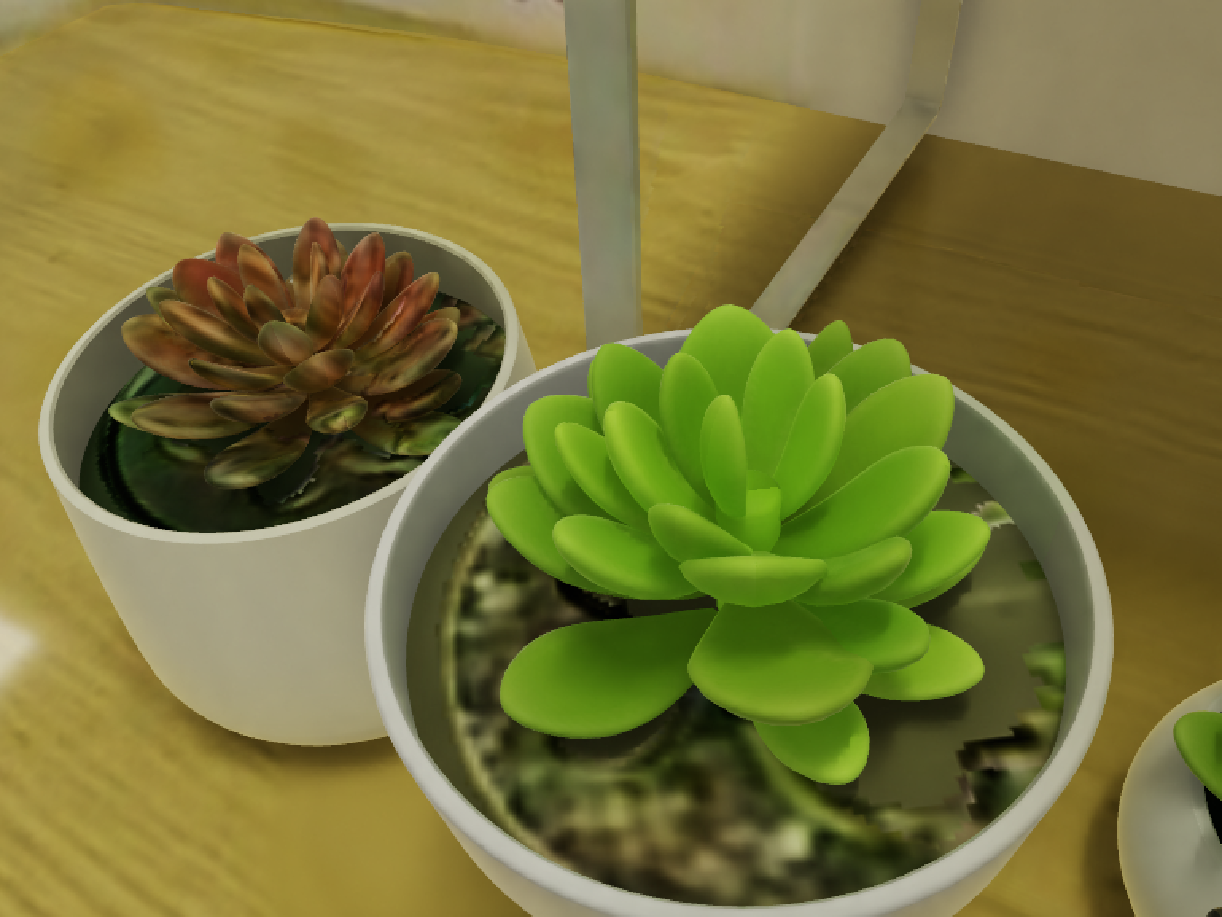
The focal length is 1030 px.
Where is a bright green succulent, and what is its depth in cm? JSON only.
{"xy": [831, 602], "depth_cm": 10.9}
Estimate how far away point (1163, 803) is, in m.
0.157
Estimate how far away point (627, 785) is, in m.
0.123
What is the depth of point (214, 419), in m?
0.187
